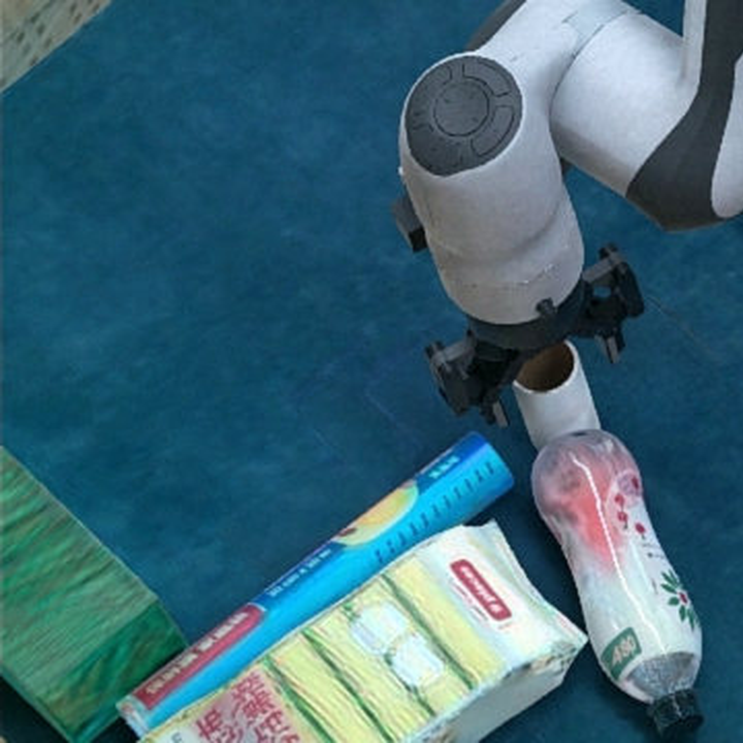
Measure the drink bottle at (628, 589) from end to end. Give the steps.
Real size ~ 18.7 cm
Edge pixels: (566, 433), (670, 695)
Size in pixels = sqrt((670 - 566)**2 + (695 - 433)**2) = 282 px
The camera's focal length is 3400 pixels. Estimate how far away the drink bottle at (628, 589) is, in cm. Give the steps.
Distance from the camera = focal length * real size / size in pixels = 3400 * 18.7 / 282 = 225.5 cm
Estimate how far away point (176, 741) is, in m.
2.112
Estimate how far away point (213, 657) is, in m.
2.162
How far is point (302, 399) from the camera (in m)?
2.291
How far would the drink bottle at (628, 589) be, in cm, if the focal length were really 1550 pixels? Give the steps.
Distance from the camera = focal length * real size / size in pixels = 1550 * 18.7 / 282 = 102.8 cm
